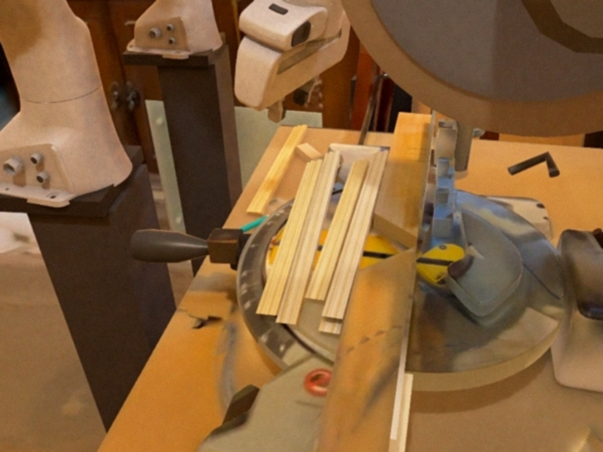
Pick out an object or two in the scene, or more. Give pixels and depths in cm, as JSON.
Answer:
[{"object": "pale wood molding", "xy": [280, 166], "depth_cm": 91.1}]

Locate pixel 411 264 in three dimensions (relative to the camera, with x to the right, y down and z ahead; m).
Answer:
(0.105, 0.037, 0.556)

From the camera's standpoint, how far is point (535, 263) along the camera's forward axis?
1.909 ft

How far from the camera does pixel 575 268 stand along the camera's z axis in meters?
0.556

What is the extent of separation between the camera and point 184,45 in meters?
1.317

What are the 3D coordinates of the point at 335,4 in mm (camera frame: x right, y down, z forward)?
(37, -241, 626)

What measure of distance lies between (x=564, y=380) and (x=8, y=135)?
769mm

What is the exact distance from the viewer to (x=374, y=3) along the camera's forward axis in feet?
1.453

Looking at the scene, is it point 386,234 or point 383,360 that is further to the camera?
point 386,234

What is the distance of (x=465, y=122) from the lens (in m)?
0.488

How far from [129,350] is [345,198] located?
1.813 ft

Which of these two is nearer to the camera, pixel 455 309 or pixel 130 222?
pixel 455 309

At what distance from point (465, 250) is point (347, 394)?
9.43 inches

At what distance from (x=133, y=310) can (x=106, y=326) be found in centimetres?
7.1

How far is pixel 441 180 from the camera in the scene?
0.677m

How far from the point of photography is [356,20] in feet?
1.508

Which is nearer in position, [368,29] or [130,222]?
[368,29]

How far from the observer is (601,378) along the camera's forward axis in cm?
54.0
